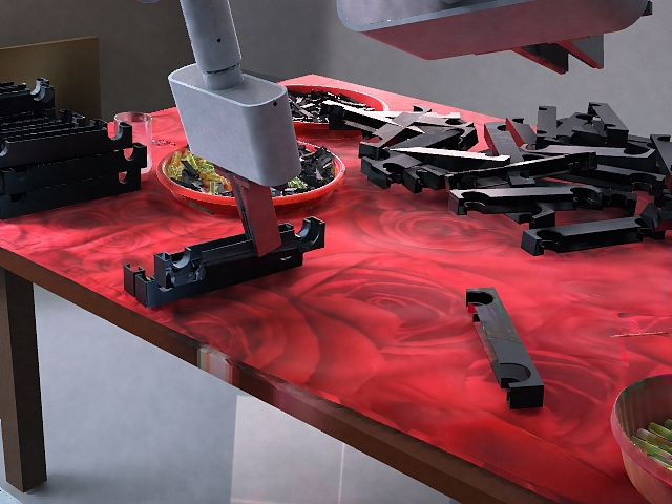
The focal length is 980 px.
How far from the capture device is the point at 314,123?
1.52 meters

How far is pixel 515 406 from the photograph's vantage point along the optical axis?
0.85 m

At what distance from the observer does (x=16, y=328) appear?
1.44 m

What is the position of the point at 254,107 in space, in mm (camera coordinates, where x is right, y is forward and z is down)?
(-72, 867, -127)

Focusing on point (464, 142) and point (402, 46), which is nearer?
point (402, 46)

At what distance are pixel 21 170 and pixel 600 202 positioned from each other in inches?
28.46

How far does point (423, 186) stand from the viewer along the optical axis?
132.1cm

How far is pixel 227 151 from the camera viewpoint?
3.075 feet

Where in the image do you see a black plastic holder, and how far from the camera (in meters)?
(213,260), 0.983 meters

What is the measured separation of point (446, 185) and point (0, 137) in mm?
566

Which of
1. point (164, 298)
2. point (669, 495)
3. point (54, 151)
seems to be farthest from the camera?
point (54, 151)

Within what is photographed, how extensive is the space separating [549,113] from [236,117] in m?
0.82

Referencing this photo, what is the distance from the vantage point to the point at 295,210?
4.106 feet

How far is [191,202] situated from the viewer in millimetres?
1249

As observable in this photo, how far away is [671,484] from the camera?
691mm

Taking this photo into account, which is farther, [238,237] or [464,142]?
[464,142]

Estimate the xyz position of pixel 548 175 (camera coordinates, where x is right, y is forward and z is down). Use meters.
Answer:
(0.277, 1.280, -0.099)

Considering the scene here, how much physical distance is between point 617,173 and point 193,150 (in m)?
0.59
